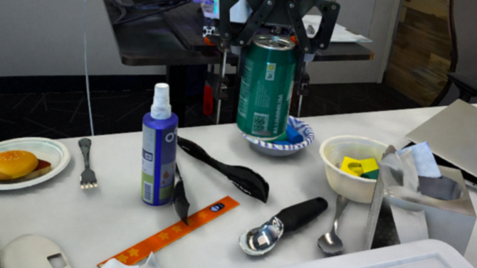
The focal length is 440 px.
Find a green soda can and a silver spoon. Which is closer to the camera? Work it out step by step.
Green soda can: at (265, 77), depth ≈ 50.8 cm
Silver spoon: at (325, 242), depth ≈ 62.6 cm
Comparison: 50.8 < 62.6
Closer: green soda can
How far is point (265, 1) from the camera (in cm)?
49.2
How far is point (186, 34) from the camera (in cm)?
100.4
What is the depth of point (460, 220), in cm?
51.5
